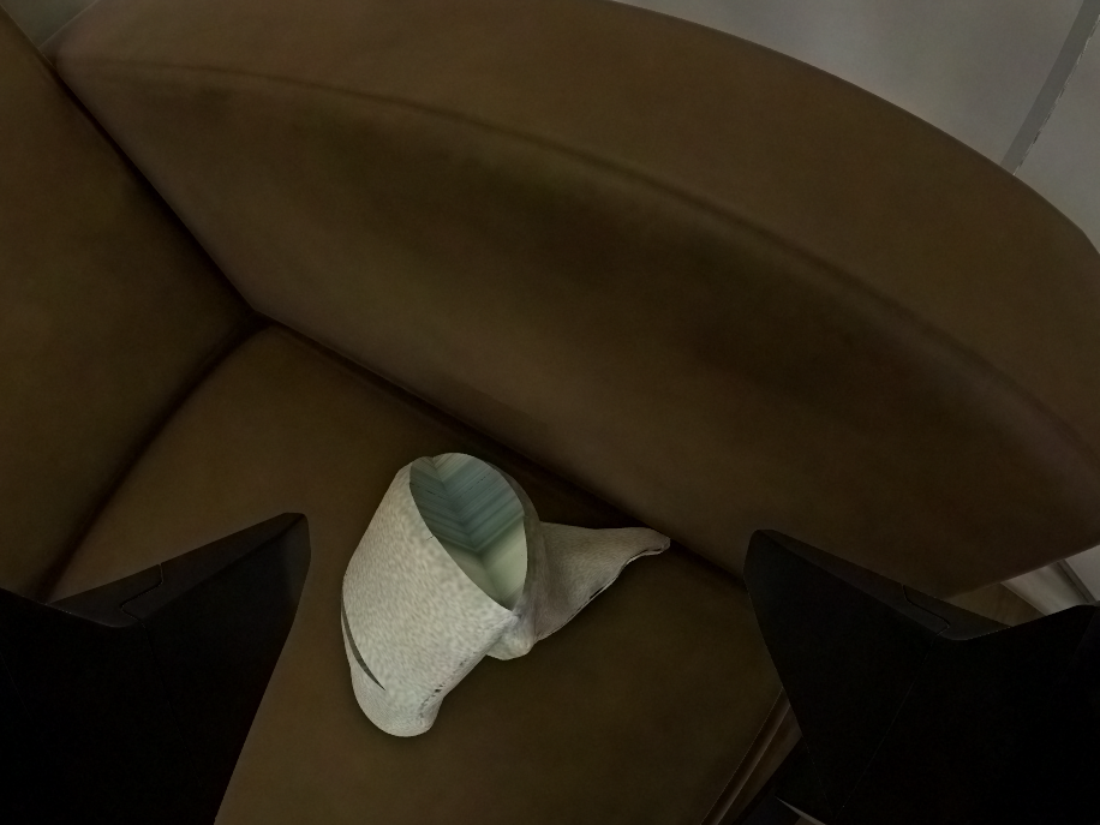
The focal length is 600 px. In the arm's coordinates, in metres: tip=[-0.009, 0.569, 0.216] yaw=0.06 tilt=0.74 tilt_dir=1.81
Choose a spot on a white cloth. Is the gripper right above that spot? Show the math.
White cloth: pixel (446, 602)
Spot straight below the gripper: (562, 635)
Error right in the image: about -0.043 m
Error up in the image: about 0.005 m
Image right, in the arm's axes = (cos(yaw), sin(yaw)) = (cos(0.06), sin(0.06)) = (0.998, 0.060)
Image up, in the arm's axes = (-sin(yaw), cos(yaw)) = (-0.060, 0.998)
Move = error right * image right + error up * image up = -0.043 * (0.998, 0.060) + 0.005 * (-0.060, 0.998) = (-0.043, 0.002) m
Goal = tip + move = (-0.009, 0.569) + (-0.043, 0.002) = (-0.052, 0.571) m
Length of the move = sqrt((-0.043)^2 + 0.002^2) = 0.043 m
Lined up (within 0.02 m)? 0.043 >= 0.02, so no
